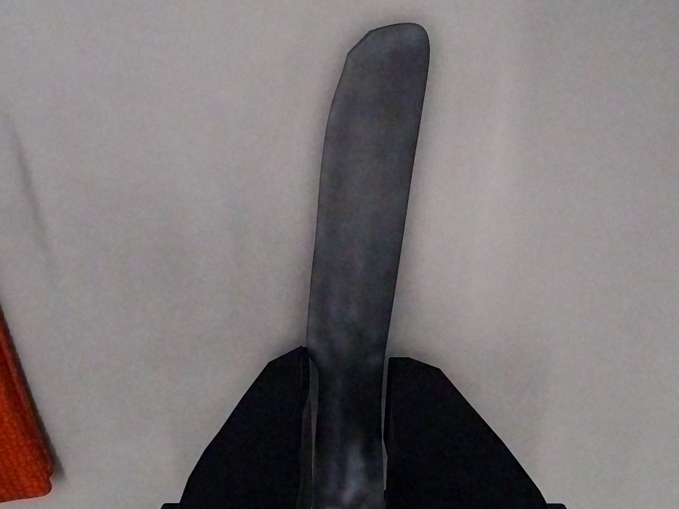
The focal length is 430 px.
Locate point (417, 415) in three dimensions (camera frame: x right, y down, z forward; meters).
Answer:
(0.013, 0.027, 0.072)

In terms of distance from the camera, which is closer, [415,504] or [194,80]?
[415,504]

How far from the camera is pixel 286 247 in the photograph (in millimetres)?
100

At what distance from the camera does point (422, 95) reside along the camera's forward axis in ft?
0.256

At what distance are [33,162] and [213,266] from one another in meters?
0.044

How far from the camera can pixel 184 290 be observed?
10.3cm

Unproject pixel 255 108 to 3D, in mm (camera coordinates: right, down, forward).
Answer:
(-18, -31, 91)

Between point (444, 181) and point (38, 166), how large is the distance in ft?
0.294

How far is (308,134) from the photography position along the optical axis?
9.3cm

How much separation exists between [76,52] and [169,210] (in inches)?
1.41

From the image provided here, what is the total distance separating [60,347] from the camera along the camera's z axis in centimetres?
10.8

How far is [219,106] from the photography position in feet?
0.298

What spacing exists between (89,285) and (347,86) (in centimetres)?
7.7

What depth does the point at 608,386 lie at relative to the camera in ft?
0.371

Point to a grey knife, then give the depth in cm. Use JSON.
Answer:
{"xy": [358, 176], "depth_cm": 8.1}

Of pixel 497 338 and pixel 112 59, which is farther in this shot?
pixel 497 338

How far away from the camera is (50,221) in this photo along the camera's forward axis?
9.8 centimetres

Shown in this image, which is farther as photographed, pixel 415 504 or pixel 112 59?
pixel 112 59
